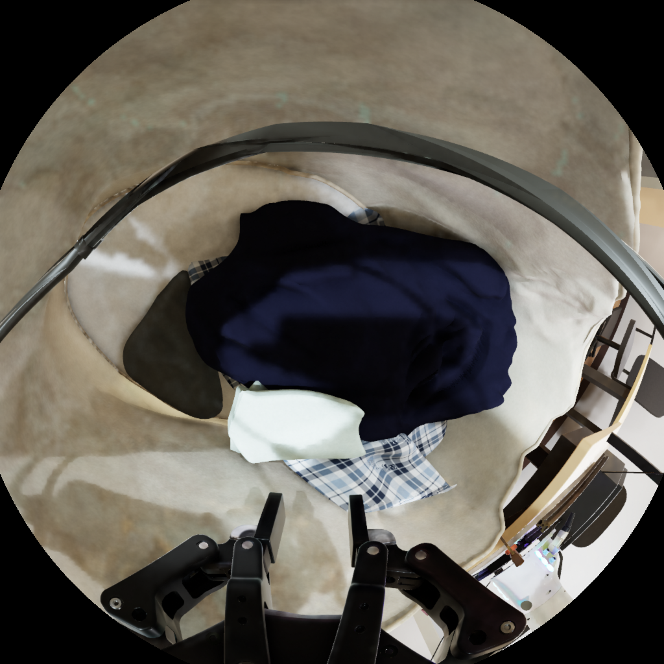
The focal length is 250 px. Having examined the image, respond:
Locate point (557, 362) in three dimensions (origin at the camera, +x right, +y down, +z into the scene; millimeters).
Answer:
(229, 31, 179)

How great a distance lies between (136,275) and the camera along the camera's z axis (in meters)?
0.204

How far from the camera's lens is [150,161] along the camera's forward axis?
0.093 metres

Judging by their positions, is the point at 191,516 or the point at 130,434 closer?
the point at 191,516

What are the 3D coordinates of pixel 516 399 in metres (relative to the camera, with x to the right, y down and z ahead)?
(0.202, 0.073, 0.213)

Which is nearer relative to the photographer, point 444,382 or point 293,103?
point 293,103

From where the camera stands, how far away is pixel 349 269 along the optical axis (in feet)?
0.626

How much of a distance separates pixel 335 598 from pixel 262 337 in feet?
0.663

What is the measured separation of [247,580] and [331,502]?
0.157 meters

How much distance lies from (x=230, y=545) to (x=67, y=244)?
18.4cm

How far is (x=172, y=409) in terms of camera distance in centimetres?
34.4

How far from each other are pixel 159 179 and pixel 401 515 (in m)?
0.297

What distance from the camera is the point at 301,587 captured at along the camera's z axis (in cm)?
10.1

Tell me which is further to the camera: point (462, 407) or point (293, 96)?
point (462, 407)

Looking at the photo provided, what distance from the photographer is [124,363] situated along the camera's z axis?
0.811 ft

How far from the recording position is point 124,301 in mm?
215

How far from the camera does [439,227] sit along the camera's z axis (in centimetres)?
19.3

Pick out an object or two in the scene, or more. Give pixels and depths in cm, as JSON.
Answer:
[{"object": "navy blue clothing", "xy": [251, 312], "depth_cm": 18.9}, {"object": "pale green clothing", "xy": [331, 421], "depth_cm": 17.1}]
